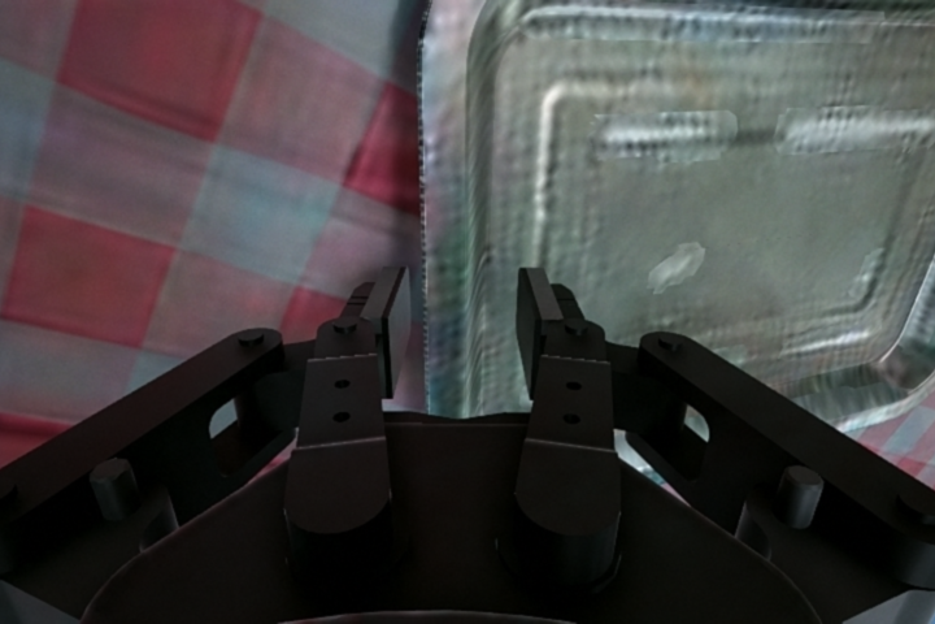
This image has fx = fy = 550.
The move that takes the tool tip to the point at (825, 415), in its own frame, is 16.0 cm right, 8.0 cm down and 5.9 cm forward.
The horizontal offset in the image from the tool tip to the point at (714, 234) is 8.9 cm right.
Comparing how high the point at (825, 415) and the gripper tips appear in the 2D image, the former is lower.
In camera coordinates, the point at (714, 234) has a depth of 19.3 cm.
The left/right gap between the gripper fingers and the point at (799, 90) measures 10.9 cm right.
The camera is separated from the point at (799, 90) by 17.8 cm.
